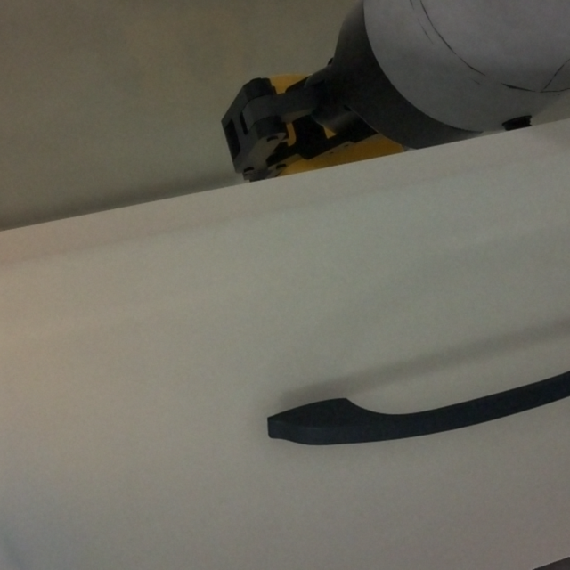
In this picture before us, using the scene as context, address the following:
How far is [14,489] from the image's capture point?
40.6 cm

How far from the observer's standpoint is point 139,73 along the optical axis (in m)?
0.766

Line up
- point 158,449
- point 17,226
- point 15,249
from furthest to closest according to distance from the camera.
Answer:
point 17,226 → point 158,449 → point 15,249

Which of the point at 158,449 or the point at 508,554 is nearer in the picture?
the point at 158,449

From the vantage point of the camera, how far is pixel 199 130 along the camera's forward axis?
31.16 inches

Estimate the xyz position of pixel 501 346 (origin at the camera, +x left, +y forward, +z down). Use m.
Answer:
(-0.066, 0.459, 0.019)

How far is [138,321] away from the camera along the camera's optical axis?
404 millimetres

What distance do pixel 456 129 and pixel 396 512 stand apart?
0.181m

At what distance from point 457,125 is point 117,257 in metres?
0.206

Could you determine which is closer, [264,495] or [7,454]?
[7,454]

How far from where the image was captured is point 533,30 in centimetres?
48.6

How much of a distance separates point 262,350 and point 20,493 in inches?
3.05

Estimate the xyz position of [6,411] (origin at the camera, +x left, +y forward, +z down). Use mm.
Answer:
(74, 397, 34)

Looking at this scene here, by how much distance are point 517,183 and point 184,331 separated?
0.108 meters

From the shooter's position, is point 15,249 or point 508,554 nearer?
point 15,249

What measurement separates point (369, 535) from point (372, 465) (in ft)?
0.081

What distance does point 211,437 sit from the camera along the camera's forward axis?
426 millimetres

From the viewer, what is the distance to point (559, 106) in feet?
2.274

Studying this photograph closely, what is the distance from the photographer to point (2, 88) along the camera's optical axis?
0.737m

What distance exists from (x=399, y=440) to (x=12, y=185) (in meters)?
0.362

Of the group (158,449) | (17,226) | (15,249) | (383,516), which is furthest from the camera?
(17,226)

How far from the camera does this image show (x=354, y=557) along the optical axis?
463 mm

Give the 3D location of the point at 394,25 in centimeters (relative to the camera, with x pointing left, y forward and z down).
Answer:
(-4.0, 53.9, -9.3)
